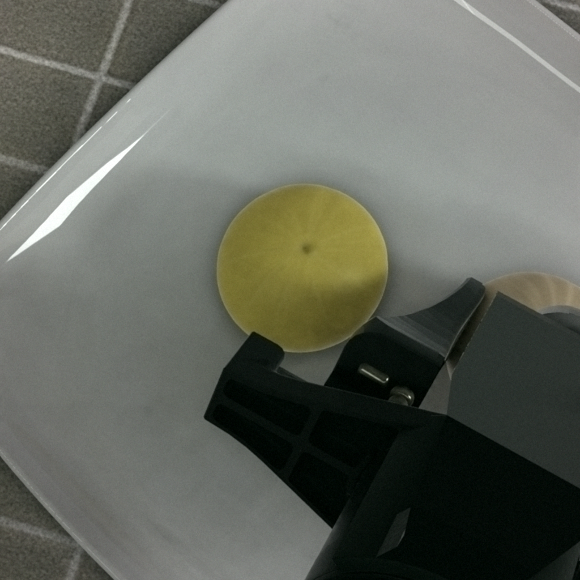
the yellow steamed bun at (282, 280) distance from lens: 0.382 metres
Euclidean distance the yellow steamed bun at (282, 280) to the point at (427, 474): 0.138 metres
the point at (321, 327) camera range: 0.387 metres
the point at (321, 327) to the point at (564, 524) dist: 0.148 metres
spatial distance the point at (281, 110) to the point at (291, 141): 0.012 metres
